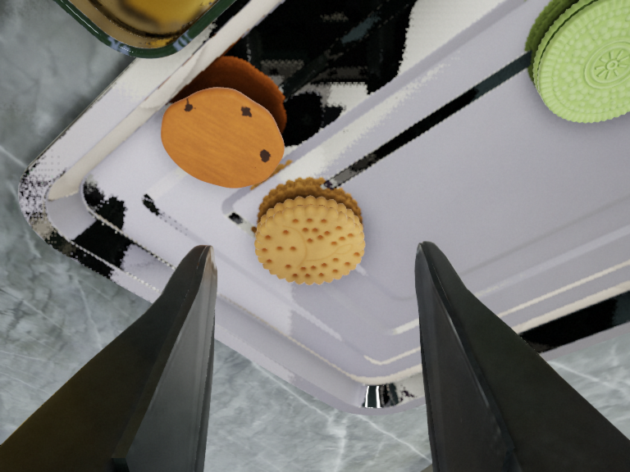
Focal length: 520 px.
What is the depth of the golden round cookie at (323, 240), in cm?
22.1
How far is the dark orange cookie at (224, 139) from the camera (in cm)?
18.3
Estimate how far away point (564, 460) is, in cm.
8.9
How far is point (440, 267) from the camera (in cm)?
14.0
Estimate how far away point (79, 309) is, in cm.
27.7
